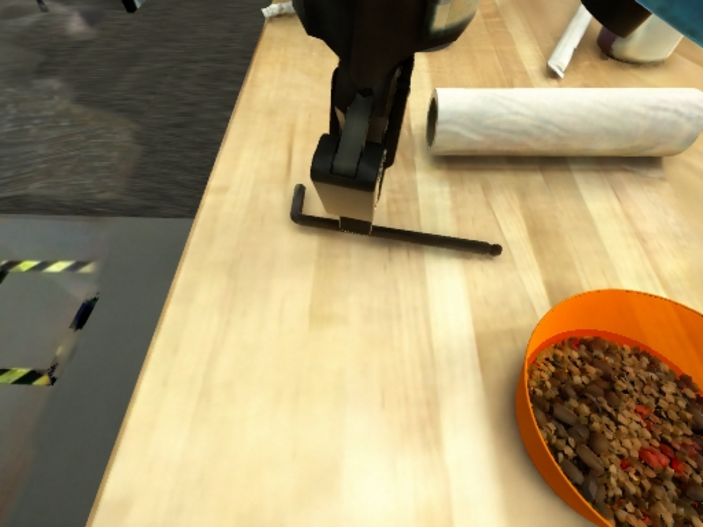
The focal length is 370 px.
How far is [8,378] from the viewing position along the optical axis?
4.003 ft

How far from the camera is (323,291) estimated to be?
0.826 feet

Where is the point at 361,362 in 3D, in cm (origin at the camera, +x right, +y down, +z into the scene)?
(0.6, 6.0, 22.4)

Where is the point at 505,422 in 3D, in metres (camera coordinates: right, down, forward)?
(0.085, 0.087, 0.204)

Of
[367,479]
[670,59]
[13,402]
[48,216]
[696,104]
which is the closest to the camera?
[367,479]

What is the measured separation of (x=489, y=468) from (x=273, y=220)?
0.705 feet

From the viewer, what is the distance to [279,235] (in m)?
0.280

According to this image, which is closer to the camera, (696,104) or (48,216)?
(696,104)

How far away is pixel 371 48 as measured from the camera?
13.2cm

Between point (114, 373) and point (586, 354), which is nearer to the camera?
point (586, 354)

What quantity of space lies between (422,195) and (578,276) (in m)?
0.127

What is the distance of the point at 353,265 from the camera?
264 millimetres

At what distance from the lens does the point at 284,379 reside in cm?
21.9

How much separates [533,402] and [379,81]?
174 millimetres

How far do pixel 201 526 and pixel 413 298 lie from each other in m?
0.169

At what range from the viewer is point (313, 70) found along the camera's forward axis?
16.18 inches

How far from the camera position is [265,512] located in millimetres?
182

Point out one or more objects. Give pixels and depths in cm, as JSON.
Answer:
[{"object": "orange bowl", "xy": [674, 349], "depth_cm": 20.2}, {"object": "thick white roll", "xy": [622, 120], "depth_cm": 28.3}, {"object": "black hex key", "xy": [466, 244], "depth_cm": 26.2}]
